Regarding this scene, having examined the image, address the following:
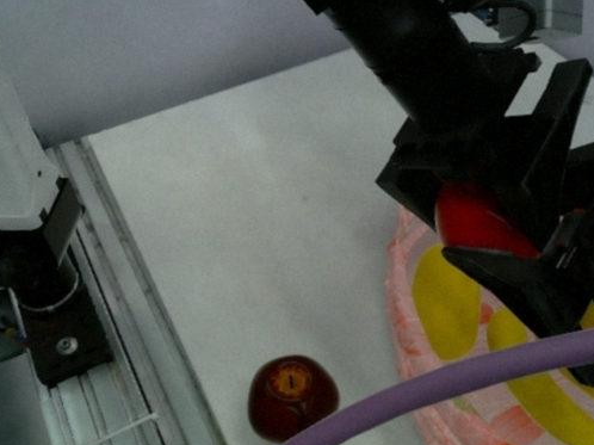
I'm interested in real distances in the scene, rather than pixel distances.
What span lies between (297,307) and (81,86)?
0.472 m

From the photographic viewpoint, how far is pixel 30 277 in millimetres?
546

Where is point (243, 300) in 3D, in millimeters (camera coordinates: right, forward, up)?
(-57, 658, -83)

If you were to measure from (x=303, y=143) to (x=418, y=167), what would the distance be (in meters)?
0.438

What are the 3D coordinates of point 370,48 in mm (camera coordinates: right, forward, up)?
(43, 357, 102)

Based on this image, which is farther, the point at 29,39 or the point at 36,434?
the point at 29,39

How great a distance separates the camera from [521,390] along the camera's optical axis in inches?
21.73

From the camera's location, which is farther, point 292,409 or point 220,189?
point 220,189

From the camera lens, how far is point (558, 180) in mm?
394

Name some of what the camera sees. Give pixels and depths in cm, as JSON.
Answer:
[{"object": "bananas", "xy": [560, 421], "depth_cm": 53.5}]

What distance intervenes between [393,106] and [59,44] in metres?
0.468

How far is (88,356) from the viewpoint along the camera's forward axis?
0.588 m

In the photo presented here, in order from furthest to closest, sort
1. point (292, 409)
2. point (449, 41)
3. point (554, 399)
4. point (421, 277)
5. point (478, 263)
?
point (421, 277) > point (554, 399) > point (292, 409) > point (478, 263) > point (449, 41)

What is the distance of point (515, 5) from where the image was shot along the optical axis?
1.171 ft

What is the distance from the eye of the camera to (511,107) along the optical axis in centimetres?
87.1

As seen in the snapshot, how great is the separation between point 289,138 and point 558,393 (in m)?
0.456

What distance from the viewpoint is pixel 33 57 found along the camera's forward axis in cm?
80.1

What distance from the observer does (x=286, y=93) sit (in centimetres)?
89.9
